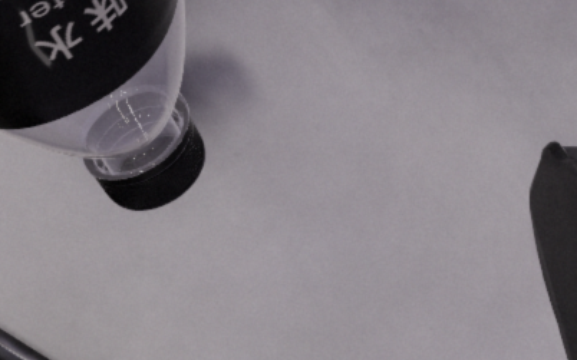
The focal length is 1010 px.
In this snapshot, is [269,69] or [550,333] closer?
[269,69]

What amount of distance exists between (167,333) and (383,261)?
0.09 m

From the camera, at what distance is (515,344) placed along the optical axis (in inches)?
15.72

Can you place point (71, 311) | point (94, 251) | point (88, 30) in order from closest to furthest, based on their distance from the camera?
point (88, 30) < point (94, 251) < point (71, 311)

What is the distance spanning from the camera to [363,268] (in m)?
0.36

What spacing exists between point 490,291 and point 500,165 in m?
0.07

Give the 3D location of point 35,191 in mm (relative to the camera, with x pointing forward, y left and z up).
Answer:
(321, 81, -4)

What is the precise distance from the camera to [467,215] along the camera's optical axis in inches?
13.52

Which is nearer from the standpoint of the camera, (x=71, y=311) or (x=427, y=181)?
(x=427, y=181)

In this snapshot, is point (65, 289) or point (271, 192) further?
point (65, 289)

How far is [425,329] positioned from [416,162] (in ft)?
0.29

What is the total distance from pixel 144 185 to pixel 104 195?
7.1 centimetres

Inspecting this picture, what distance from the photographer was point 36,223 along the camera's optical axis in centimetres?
33.2

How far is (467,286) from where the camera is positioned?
1.216 feet

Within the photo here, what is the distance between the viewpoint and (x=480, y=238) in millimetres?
352

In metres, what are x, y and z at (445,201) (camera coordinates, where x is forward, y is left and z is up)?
(0.338, -0.052, -0.007)

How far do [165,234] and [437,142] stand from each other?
0.10m

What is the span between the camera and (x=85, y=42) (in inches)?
8.04

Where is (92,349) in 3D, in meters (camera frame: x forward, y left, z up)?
(0.384, 0.075, -0.065)

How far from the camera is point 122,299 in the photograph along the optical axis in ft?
1.19

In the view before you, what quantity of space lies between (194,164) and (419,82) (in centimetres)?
7.6

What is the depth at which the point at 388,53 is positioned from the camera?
11.47 inches

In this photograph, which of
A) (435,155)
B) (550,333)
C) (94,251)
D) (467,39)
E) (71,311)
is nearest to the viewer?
(467,39)
